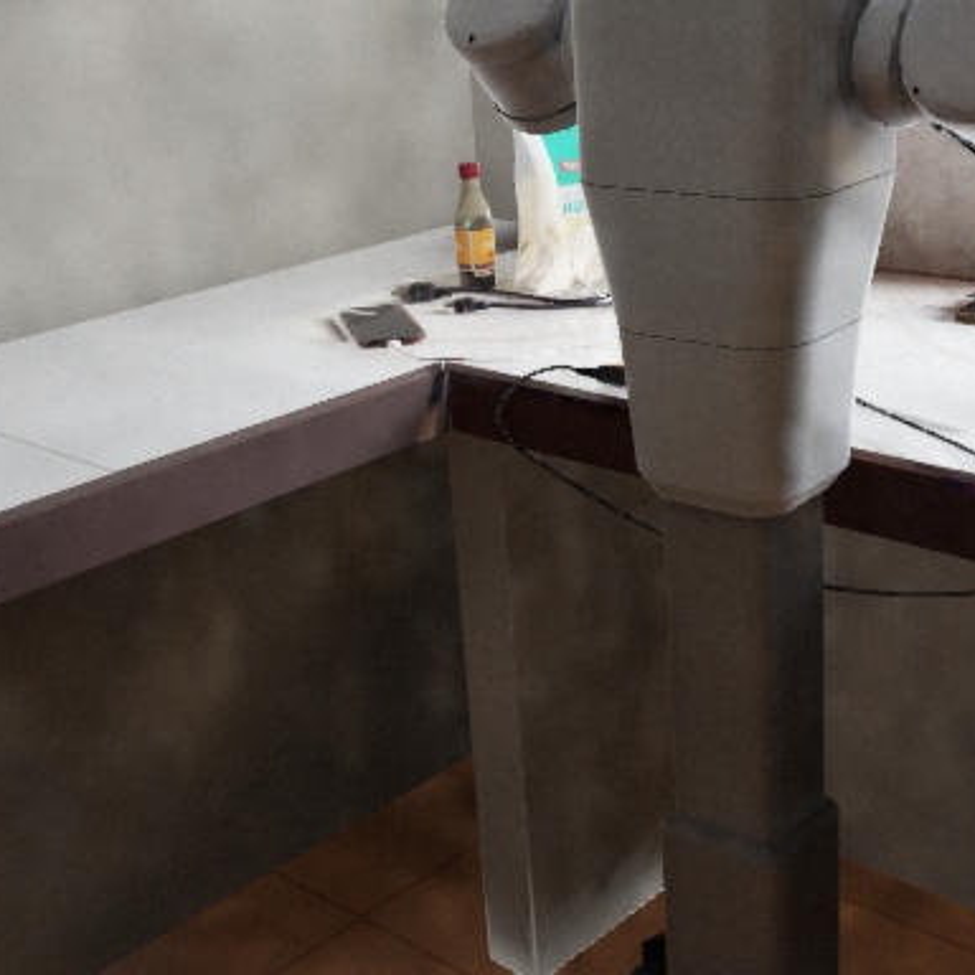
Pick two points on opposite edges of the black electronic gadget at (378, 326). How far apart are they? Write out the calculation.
Real span ≈ 8.2 cm
Edges: (348, 329), (418, 323)
Apparent span = √((418 - 348)² + (329 - 323)²) = 70 px
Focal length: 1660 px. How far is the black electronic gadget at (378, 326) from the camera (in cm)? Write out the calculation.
Distance = focal length · real span / apparent span = 1660 · 8.2 / 70 = 194.5 cm
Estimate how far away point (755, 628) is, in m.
1.31
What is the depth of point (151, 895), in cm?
232.8
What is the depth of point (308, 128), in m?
2.27
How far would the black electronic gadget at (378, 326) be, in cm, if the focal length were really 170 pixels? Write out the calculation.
Distance = focal length · real span / apparent span = 170 · 8.2 / 70 = 19.9 cm
